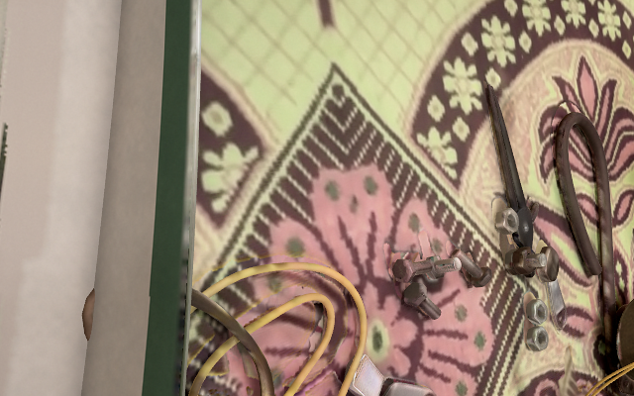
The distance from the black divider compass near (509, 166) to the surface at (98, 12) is 235 mm.
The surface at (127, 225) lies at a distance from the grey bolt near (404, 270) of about 138 mm.
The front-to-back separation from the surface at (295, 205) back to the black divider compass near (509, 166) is 91 mm.
